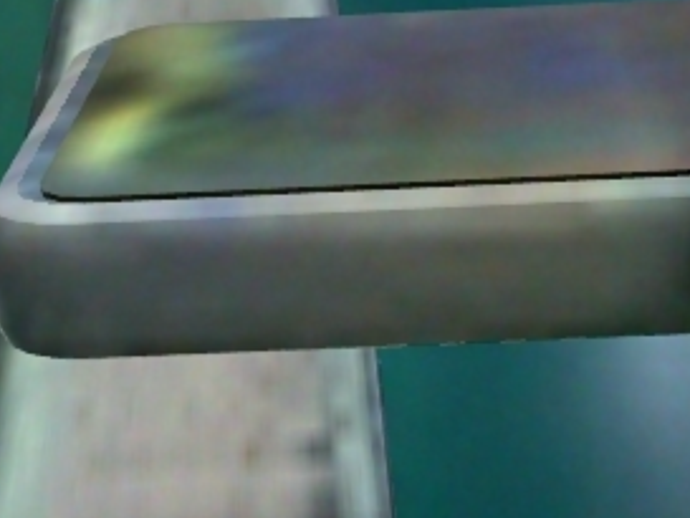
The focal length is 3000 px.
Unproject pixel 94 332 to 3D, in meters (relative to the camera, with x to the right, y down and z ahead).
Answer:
(-0.019, 0.006, 0.226)

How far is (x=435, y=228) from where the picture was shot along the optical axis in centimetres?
22.1

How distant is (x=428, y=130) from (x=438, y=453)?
9.6 centimetres

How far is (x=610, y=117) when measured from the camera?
235mm

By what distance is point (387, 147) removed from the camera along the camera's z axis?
0.760 ft

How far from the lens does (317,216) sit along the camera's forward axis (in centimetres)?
22.2

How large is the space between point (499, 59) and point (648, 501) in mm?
74

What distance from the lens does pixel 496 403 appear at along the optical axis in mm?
338

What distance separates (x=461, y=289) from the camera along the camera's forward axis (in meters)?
0.222

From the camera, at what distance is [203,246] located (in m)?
0.223

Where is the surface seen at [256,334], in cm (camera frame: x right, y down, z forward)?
(-0.7, 0.6, 22.5)

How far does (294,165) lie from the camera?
0.752 feet

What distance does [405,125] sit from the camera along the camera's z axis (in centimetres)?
23.7

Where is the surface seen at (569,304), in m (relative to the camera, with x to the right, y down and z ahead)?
(0.017, 0.003, 0.222)
